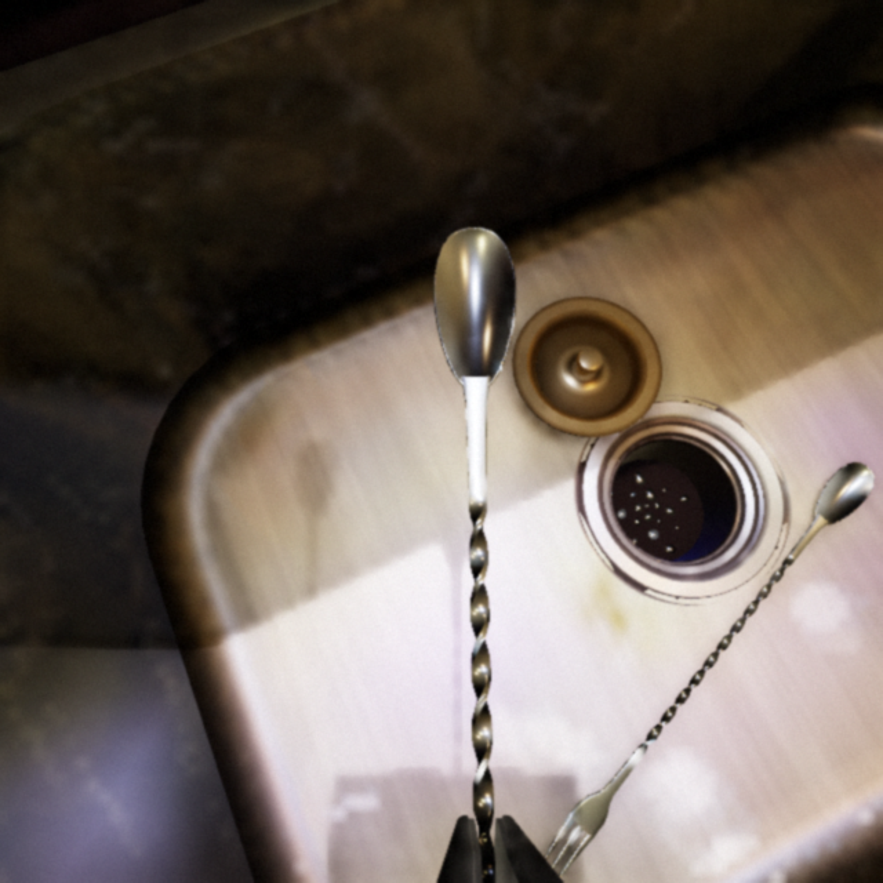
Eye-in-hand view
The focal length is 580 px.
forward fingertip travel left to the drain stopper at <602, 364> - 24.6cm
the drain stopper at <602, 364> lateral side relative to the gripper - Right
